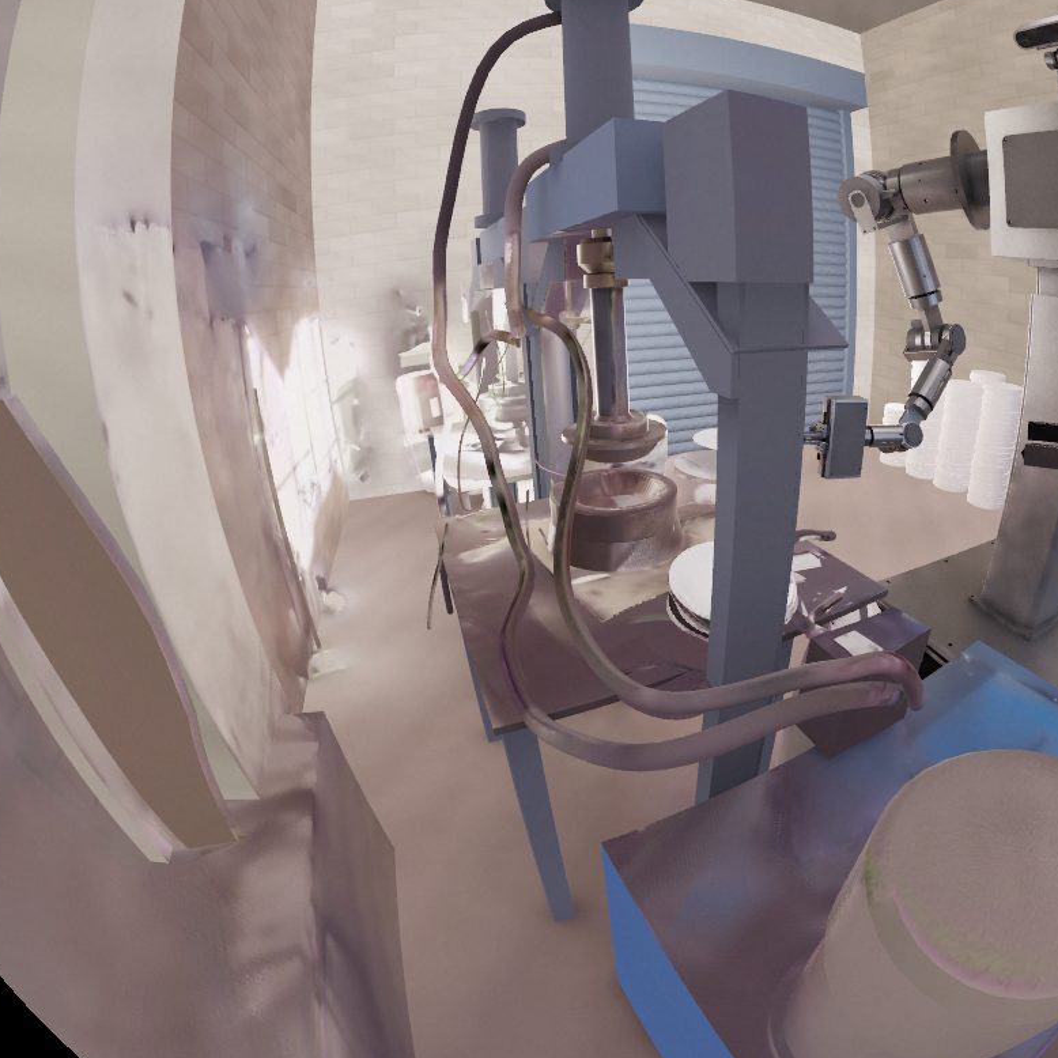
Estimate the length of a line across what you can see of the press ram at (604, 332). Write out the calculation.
Physical span ≈ 32.1 cm
Endpoints: (587, 238), (629, 462)
Span in pixels = √((629 - 587)² + (462 - 238)²) = 228 px
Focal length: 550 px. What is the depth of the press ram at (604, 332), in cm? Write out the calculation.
Distance from the camera = focal length · physical span / span in pixels = 550 · 32.1 / 228 = 77.4 cm
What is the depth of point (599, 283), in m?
0.734
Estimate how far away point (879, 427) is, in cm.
104.1
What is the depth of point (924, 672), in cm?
100.9
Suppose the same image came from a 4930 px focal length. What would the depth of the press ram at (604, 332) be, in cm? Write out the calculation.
Distance from the camera = focal length · physical span / span in pixels = 4930 · 32.1 / 228 = 694.1 cm
